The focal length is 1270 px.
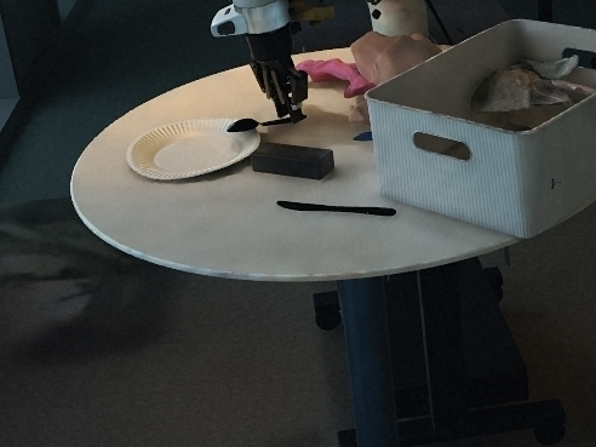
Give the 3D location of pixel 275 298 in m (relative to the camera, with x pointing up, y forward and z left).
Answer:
(-0.229, 3.869, 0.068)

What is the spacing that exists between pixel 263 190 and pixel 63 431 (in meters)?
1.632

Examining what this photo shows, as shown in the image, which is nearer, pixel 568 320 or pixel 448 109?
pixel 448 109

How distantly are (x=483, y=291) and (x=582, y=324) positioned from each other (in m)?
0.360

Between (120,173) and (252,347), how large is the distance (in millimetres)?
1624

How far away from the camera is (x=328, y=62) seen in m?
2.312

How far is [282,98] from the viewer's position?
213.7cm

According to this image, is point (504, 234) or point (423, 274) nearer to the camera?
point (504, 234)

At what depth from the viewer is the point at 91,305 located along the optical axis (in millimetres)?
3963

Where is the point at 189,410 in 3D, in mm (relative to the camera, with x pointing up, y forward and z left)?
(-497, 3387, 289)

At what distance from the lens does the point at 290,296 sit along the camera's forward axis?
152.46 inches

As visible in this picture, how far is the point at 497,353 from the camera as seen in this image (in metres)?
3.101

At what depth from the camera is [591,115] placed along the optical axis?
1746 mm

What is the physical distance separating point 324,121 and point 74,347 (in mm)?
1805

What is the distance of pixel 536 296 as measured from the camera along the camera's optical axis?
370.5 cm

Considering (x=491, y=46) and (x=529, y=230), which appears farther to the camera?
(x=491, y=46)

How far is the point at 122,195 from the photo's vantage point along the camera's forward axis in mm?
2001
